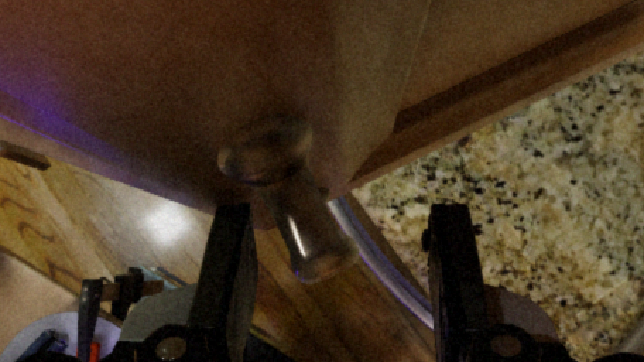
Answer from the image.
Operator: Let me check the distance from the metal wire utensil seen at (639, 337) to the point at (530, 215).
Robot: 15.9cm
Operator: I'm trying to figure out how much farther back the metal wire utensil seen at (639, 337) is than the point at (349, 0). Any idea?
Robot: 63.7cm
Operator: I'm trying to figure out if the point at (348, 142) or the point at (530, 215) is closer to the camera. Which?
Robot: the point at (348, 142)
Operator: What's the distance to the point at (141, 133) from the camera position?
Robot: 8.2cm
Operator: Find the distance between the point at (472, 50) and the camera.
Robot: 17.2cm
Operator: Identify whichever of the point at (359, 328) and the point at (103, 85) lies farther from the camera.
Robot: the point at (359, 328)
Operator: how far is the point at (348, 142) from the point at (141, 133) in real life
Robot: 7.8cm
